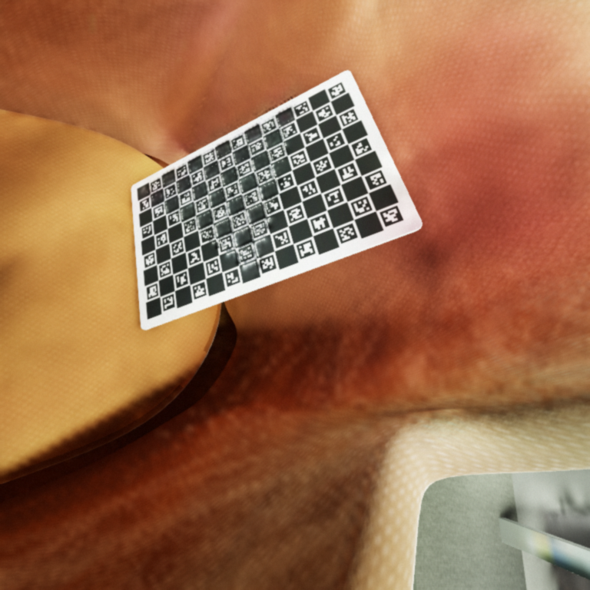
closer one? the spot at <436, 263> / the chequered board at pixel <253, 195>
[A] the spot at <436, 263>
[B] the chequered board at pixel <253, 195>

[A]

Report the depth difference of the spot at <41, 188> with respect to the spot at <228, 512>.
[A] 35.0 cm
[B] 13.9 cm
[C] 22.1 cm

[B]

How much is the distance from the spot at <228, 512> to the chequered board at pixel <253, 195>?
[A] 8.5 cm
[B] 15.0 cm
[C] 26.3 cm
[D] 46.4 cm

[C]

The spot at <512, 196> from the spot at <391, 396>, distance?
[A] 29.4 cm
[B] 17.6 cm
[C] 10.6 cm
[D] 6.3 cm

[B]

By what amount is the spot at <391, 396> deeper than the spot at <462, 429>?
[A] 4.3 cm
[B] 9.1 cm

[A]

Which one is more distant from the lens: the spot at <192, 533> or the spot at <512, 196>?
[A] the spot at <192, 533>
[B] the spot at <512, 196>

[B]

